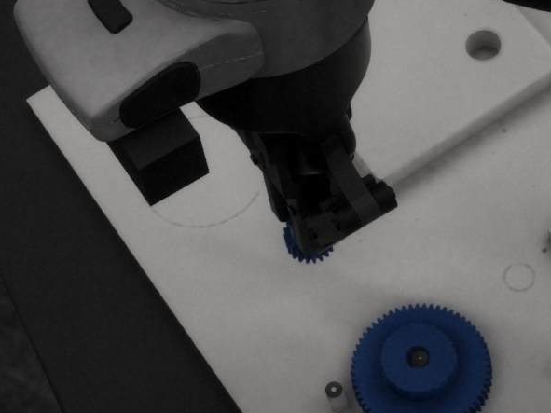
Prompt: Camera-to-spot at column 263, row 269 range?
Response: about 38.2 inches

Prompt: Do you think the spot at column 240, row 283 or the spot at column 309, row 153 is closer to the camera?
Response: the spot at column 309, row 153

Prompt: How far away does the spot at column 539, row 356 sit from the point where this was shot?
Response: about 36.5 inches

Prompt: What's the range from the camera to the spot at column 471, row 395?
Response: about 35.9 inches

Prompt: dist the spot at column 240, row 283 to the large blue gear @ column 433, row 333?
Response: about 4.0 inches

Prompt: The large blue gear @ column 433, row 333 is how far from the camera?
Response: about 36.1 inches

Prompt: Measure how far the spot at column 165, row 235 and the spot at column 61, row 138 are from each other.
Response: about 3.1 inches

